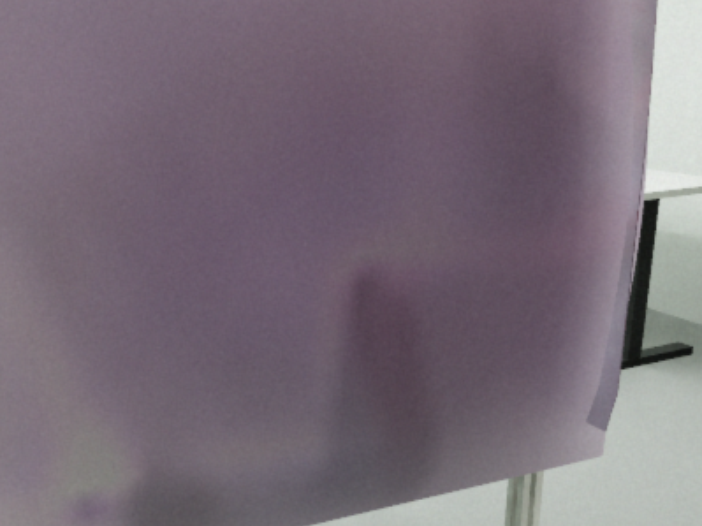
what depth is pixel (7, 36) at
[A] 47 centimetres
[B] 26 centimetres
[C] 85 centimetres
[D] 154 centimetres
[C]
What's the range from the camera to pixel (475, 213)?
[A] 62 centimetres
[B] 117 centimetres
[B]
Which one is deeper in the image, pixel (146, 365) or pixel (546, 387)?
[A] pixel (146, 365)
[B] pixel (546, 387)
[B]
